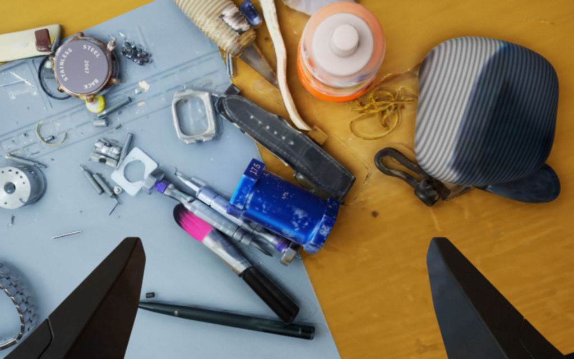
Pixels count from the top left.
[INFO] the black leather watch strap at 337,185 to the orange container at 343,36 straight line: 124 millimetres.
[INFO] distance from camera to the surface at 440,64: 316 millimetres.
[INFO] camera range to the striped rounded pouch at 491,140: 309 millimetres.
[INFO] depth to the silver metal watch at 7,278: 360 millimetres.
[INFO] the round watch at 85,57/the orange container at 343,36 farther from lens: The round watch.
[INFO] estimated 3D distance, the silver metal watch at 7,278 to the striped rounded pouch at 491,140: 364 millimetres.
